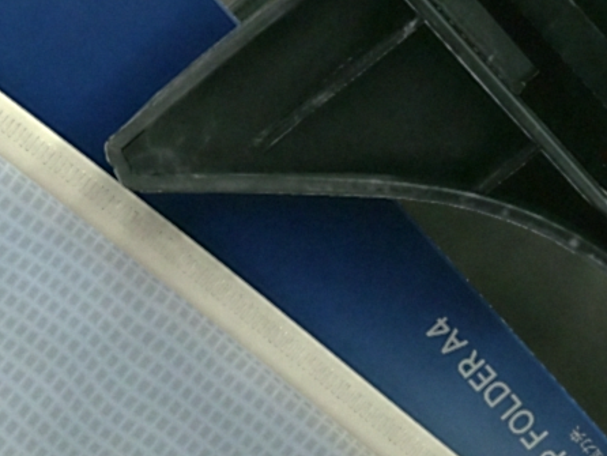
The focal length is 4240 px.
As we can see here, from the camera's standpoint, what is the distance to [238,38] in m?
0.938

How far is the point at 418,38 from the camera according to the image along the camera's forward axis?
94.7 cm

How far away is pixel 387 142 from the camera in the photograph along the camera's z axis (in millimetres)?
950

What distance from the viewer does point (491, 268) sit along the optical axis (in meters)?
1.068

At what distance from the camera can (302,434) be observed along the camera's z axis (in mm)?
983

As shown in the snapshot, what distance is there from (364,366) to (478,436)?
3.1 cm

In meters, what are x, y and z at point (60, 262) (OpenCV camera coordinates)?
(-0.056, 0.008, 0.979)

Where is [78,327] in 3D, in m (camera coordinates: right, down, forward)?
(-0.052, 0.023, 0.981)

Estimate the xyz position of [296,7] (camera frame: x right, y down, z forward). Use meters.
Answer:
(-0.002, -0.049, 0.945)

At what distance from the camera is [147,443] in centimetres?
98.4

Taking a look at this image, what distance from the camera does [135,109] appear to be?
97.8 centimetres

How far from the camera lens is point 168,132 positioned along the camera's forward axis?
950 millimetres

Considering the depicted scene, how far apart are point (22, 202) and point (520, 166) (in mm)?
120

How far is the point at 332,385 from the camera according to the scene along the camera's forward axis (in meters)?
0.980
